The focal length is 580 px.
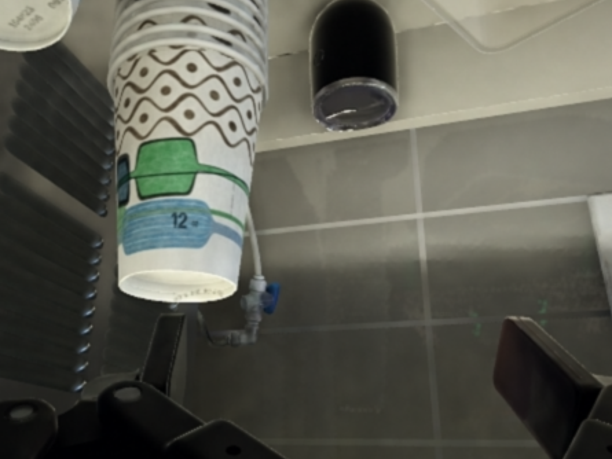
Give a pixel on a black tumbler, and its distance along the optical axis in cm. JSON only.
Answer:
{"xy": [350, 70], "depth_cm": 53.4}

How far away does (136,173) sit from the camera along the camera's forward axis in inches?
10.77

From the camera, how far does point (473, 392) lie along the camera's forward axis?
1.622ft

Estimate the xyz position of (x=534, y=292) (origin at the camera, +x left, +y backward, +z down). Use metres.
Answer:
(-0.197, -0.515, 0.055)

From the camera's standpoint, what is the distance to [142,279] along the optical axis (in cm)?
30.2

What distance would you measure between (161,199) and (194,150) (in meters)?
0.029

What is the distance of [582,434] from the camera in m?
0.099

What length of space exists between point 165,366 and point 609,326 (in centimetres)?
46.2

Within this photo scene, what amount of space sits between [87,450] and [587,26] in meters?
0.614

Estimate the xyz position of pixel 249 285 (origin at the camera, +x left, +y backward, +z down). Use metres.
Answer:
(0.058, -0.584, 0.057)

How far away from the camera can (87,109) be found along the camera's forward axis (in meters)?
0.377

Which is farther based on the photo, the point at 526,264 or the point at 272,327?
the point at 272,327

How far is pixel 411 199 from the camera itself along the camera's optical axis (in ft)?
1.891

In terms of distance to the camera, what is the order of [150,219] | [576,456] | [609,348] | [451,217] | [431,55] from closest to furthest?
1. [576,456]
2. [150,219]
3. [609,348]
4. [451,217]
5. [431,55]

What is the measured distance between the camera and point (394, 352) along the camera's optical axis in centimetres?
52.3

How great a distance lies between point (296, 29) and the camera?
24.72 inches

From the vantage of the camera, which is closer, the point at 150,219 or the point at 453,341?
the point at 150,219

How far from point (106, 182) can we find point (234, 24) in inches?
5.97
